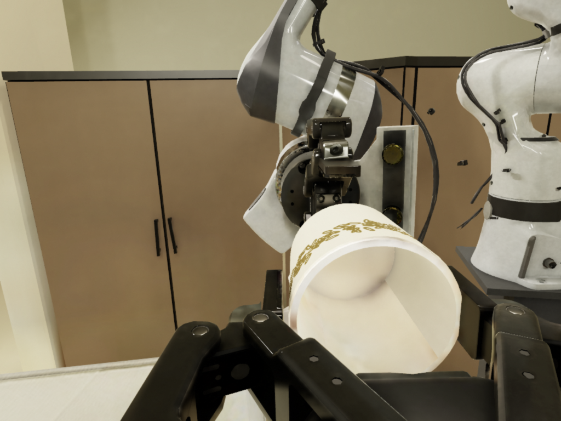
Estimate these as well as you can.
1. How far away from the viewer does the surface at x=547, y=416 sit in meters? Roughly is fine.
0.07 metres
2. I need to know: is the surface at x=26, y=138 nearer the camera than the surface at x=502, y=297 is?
no
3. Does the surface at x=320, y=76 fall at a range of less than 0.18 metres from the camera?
no
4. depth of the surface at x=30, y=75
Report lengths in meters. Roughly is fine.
1.11 metres
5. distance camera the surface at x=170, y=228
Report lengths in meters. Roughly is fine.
1.27 metres
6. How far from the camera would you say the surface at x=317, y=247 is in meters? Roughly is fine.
0.14 metres
